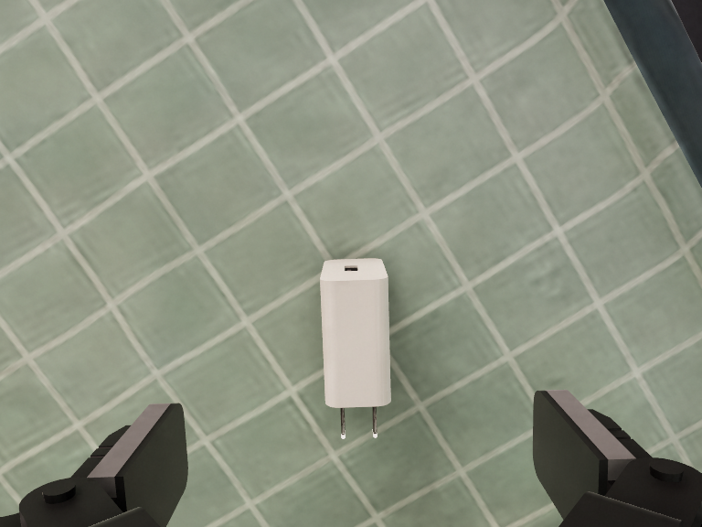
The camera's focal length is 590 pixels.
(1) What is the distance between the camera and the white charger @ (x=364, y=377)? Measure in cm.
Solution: approximately 22.1cm
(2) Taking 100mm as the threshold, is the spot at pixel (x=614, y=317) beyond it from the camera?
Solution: yes
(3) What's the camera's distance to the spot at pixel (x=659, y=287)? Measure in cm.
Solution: approximately 26.9cm
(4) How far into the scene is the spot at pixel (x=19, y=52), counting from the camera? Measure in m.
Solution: approximately 0.250m
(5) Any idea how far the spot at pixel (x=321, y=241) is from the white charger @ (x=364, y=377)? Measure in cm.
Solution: approximately 7.1cm
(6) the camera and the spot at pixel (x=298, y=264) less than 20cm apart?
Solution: no
